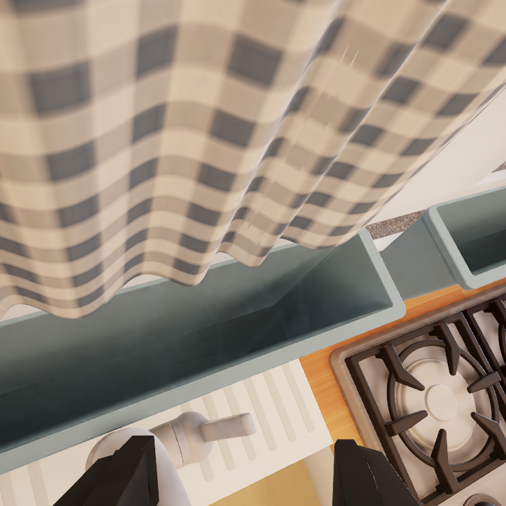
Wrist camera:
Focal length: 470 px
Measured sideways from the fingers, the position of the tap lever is 0.046 metres left.
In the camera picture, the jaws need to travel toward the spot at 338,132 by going up.
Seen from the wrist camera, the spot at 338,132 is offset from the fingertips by 0.024 metres right.
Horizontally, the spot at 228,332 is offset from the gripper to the left.
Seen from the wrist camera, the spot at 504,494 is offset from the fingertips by 0.208 metres right.
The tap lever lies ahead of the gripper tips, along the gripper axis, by 0.154 metres.
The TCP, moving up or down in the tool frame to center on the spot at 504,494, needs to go 0.212 metres down.
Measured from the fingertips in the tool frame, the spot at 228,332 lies 0.026 metres left, 0.053 metres down and 0.214 metres forward.
